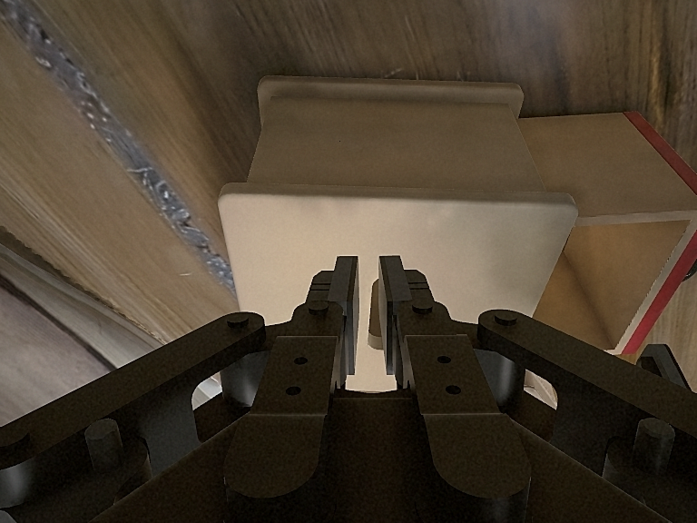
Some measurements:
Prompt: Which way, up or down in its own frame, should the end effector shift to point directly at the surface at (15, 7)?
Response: Up

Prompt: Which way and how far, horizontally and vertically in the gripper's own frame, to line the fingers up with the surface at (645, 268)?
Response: Right: 14.8 cm and down: 3.1 cm

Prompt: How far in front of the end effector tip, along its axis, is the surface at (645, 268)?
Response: Roughly 10.4 cm

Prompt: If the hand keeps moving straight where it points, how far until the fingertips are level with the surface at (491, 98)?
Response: Roughly 14.8 cm

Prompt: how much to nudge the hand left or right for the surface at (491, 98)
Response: Right: 6.9 cm

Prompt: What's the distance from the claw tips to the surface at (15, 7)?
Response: Roughly 25.0 cm

